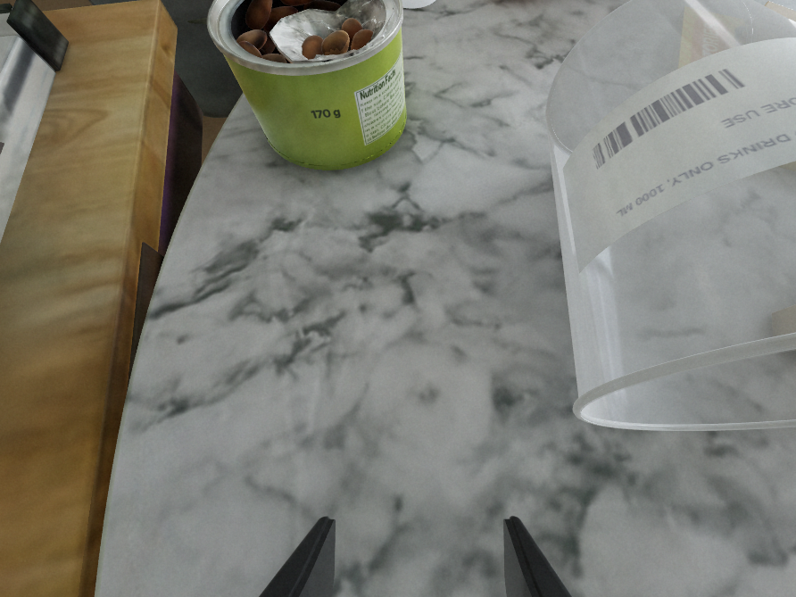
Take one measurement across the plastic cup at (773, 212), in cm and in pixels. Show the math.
Actual size ≈ 13.9 cm
Opposite edges: (773, 10), (773, 428)
Size in the image = 428 - 10 = 418 px
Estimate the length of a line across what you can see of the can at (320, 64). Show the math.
Actual size ≈ 7.6 cm
Opposite edges: (231, 68), (403, 62)
Size in the image = √((403 - 231)² + (68 - 62)²) = 172 px
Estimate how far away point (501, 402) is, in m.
0.138
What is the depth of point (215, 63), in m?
0.648
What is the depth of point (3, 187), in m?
0.206
